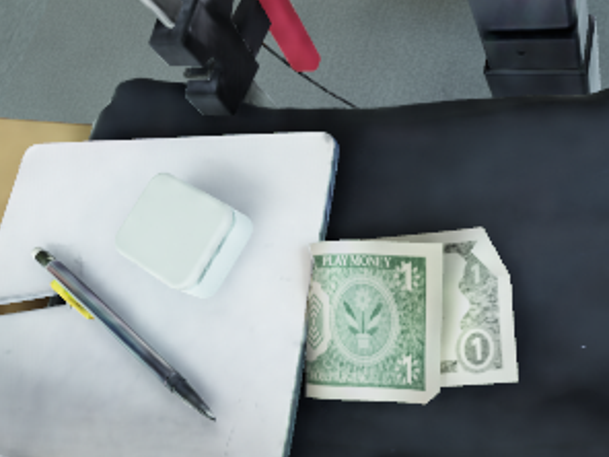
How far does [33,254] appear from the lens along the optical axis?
35.1 centimetres

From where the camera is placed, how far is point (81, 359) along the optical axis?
322mm

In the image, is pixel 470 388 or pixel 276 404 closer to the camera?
pixel 470 388

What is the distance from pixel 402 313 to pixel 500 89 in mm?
267

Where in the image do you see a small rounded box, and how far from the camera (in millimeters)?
(157,229), 299 millimeters

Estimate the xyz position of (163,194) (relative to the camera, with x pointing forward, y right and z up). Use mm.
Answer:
(304, -61, 15)

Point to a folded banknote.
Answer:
[383,307]

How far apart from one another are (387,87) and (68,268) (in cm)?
94.2

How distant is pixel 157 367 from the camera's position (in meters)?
0.289

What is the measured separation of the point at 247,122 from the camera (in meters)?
0.344

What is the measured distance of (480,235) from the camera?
0.251 m

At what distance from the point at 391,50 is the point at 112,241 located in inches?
39.06

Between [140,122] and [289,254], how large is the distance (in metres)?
0.141

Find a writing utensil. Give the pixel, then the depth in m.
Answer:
[62,274], 0.335 m

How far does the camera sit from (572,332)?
0.764ft

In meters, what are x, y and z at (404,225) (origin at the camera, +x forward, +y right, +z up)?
(0.272, 0.045, 0.001)

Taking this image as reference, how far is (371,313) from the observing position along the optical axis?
257 mm

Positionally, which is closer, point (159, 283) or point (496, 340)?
point (496, 340)

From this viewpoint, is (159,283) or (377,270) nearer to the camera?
(377,270)

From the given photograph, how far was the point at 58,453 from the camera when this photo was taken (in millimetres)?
310
